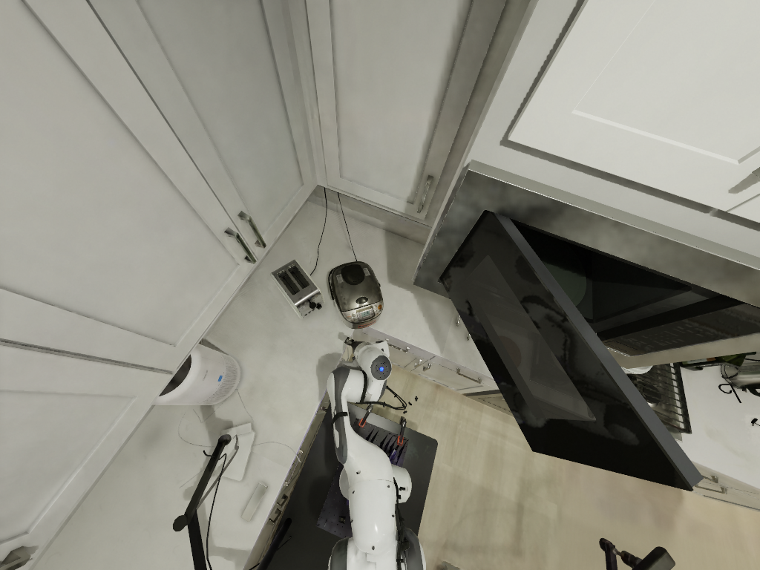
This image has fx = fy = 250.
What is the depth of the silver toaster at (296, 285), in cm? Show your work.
Actual size ≈ 27.4 cm
Edges: (282, 265), (315, 310)
Apparent size = sqrt((315 - 282)^2 + (310 - 265)^2) = 56 px
Distance from the camera = focal length * actual size / apparent size = 250 * 27.4 / 56 = 122.3 cm
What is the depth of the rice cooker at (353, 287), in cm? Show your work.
Actual size ≈ 33.6 cm
Edges: (343, 264), (371, 325)
Apparent size = sqrt((371 - 343)^2 + (325 - 264)^2) = 67 px
Distance from the camera = focal length * actual size / apparent size = 250 * 33.6 / 67 = 125.4 cm
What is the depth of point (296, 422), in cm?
109.5
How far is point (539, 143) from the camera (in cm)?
38.4
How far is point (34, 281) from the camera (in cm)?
35.5
